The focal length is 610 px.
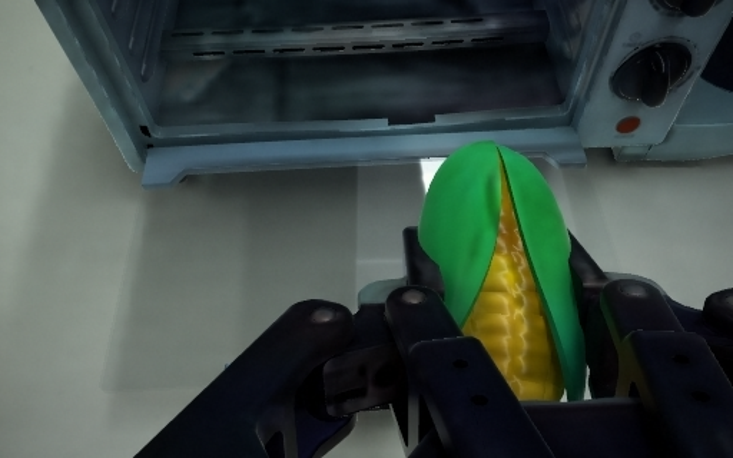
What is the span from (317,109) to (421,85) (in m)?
0.066

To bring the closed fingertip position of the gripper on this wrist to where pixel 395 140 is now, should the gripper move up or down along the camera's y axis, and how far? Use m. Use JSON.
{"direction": "up", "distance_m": 0.058}

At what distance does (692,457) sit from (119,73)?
1.018ft

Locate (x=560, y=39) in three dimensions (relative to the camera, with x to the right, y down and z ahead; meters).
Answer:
(0.110, -0.108, 0.348)

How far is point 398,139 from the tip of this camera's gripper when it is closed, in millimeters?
194

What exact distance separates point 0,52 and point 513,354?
50.0cm

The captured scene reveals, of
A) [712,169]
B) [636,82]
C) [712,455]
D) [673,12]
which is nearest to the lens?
[712,455]

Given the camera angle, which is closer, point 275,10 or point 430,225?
point 430,225

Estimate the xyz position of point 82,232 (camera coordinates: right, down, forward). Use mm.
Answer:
(-176, 2, 380)

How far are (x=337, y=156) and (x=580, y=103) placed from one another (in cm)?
14.0

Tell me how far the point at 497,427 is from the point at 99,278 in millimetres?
329

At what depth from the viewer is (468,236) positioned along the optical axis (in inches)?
5.55

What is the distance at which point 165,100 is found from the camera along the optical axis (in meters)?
0.371

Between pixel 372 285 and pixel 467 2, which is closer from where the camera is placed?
pixel 372 285

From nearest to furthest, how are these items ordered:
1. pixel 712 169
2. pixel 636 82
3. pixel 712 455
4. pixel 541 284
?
pixel 712 455 < pixel 541 284 < pixel 636 82 < pixel 712 169

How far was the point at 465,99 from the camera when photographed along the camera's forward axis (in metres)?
0.366

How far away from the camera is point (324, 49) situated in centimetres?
38.5

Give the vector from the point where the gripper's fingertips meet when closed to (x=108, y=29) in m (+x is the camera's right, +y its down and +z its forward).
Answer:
(-0.158, -0.105, 0.128)

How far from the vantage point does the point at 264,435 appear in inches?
3.78

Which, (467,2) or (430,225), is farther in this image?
(467,2)

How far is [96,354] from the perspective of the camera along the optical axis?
333 millimetres

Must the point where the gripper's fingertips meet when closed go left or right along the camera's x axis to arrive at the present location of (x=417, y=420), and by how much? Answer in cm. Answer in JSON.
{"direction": "left", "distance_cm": 2.3}

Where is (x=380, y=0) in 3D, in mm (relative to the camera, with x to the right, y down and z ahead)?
(9, -157, 421)

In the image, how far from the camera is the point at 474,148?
15.9cm

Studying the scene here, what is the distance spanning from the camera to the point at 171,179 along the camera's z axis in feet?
1.120

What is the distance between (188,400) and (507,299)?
0.761ft

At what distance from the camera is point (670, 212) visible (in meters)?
0.375
